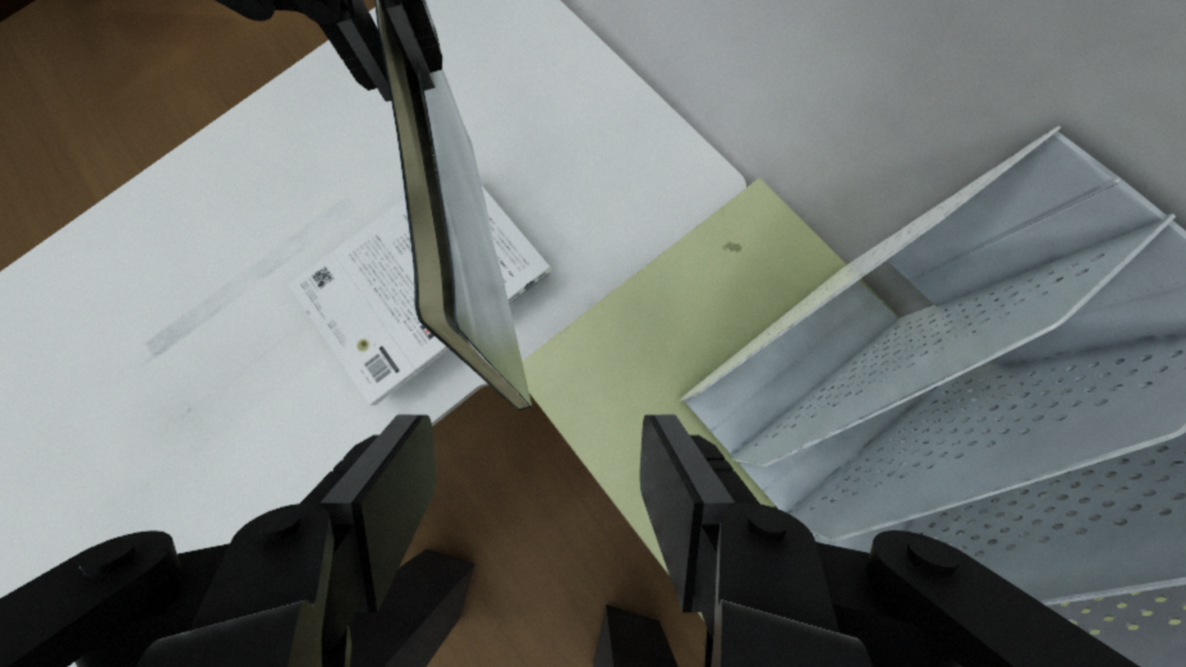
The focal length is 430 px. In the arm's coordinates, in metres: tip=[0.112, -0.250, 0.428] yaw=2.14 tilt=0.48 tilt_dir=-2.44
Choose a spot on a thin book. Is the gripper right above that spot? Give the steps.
Thin book: at (464, 308)
Spot straight below the gripper: (575, 442)
Gap right in the picture: about -0.027 m
Gap up in the picture: about 0.046 m
Picture right, in the arm's axes = (cos(yaw), sin(yaw)) = (cos(2.14), sin(2.14)) = (-0.539, 0.842)
Picture up, in the arm's axes = (-sin(yaw), cos(yaw)) = (-0.842, -0.539)
Move = gap right * picture right + gap up * picture up = -0.027 * (-0.539, 0.842) + 0.046 * (-0.842, -0.539) = (-0.024, -0.048) m
Goal = tip + move = (0.112, -0.250) + (-0.024, -0.048) = (0.088, -0.298) m
Distance to move = sqrt((-0.024)^2 + (-0.048)^2) = 0.054 m
Lined up (within 0.02 m)? 0.054 >= 0.02, so no
